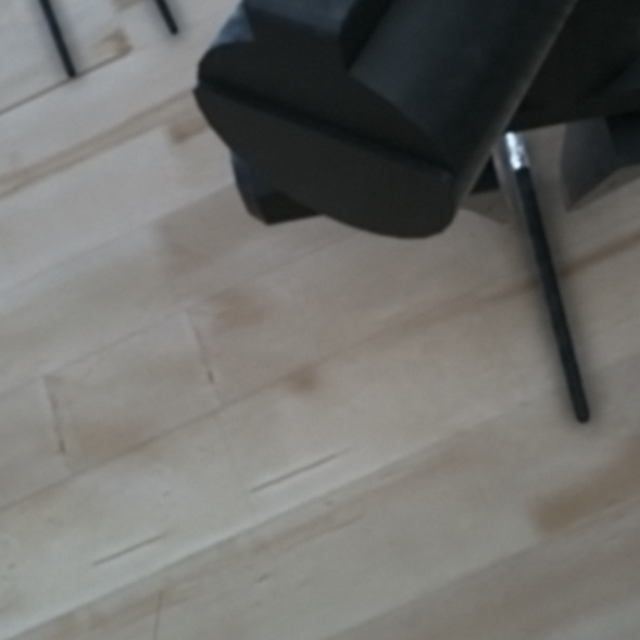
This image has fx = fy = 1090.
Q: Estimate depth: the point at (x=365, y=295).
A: 0.415 metres.
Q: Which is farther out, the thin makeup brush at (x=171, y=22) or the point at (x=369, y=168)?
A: The thin makeup brush at (x=171, y=22).
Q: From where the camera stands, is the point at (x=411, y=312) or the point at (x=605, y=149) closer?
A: The point at (x=605, y=149).
